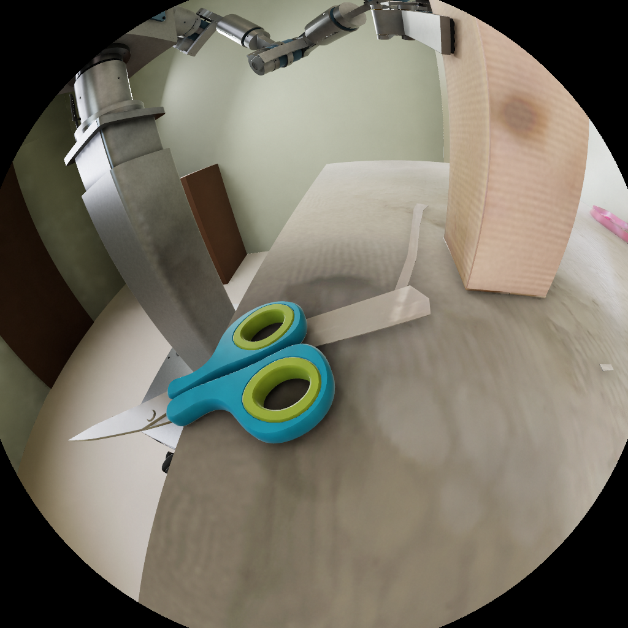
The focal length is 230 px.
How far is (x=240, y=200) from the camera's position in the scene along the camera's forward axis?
5.040 feet

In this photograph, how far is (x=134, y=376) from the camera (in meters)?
1.053

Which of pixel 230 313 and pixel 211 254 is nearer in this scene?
pixel 230 313

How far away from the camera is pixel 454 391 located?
0.066m

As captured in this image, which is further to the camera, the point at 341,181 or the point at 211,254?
the point at 211,254

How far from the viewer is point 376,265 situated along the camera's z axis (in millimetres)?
125

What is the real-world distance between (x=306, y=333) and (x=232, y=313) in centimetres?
48.0

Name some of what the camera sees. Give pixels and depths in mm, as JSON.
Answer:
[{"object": "narrow strip", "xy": [411, 259], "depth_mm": 120}, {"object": "white paper strip", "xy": [330, 329], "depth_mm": 92}]

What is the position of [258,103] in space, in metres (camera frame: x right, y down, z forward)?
(-0.354, -1.339, 1.027)

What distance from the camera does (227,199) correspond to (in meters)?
1.500

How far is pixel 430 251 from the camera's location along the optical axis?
0.129 m

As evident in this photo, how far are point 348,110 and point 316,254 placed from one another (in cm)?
150.9

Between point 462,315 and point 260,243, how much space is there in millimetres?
1861

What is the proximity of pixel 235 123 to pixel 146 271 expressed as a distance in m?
1.463

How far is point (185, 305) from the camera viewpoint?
1.236 feet

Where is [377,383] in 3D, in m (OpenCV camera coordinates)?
(0.021, 0.024, 0.074)

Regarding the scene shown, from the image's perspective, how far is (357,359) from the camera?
0.083 meters

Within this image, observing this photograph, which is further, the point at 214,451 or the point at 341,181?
the point at 341,181
